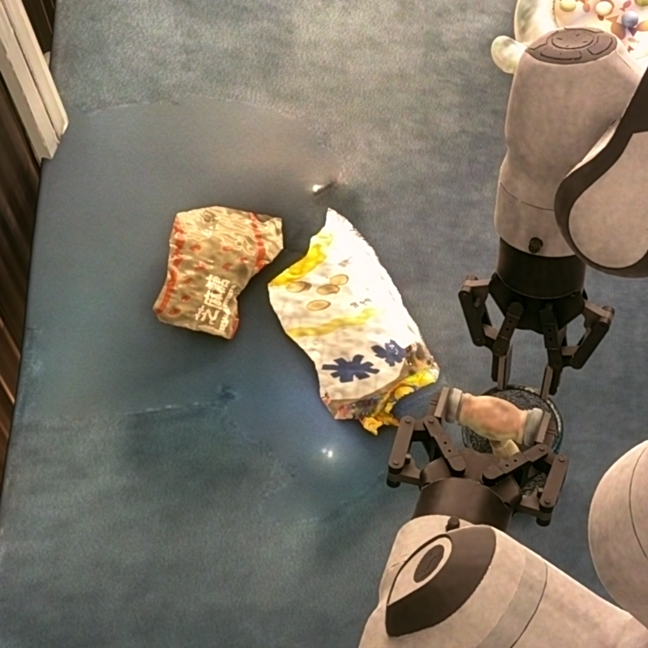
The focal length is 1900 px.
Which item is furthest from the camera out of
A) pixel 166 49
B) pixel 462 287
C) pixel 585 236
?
pixel 166 49

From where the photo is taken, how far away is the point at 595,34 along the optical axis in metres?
1.472

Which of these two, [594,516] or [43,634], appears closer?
[594,516]

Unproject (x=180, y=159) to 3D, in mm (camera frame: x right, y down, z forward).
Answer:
(-148, -169, 1948)

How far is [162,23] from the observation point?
2.031 metres

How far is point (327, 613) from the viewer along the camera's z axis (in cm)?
170.5

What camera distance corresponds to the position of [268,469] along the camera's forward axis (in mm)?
1776

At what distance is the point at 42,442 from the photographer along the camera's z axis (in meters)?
1.814

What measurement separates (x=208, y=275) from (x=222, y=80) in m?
0.255

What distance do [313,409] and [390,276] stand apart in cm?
15.9

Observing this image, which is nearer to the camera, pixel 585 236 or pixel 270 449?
pixel 585 236

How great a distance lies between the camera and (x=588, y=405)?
5.819ft

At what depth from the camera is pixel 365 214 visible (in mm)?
1895

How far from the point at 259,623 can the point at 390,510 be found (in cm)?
15.8

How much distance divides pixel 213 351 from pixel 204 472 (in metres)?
0.127

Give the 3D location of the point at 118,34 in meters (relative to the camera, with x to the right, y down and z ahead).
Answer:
(-0.220, -0.310, 2.031)

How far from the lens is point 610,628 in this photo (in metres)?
1.328
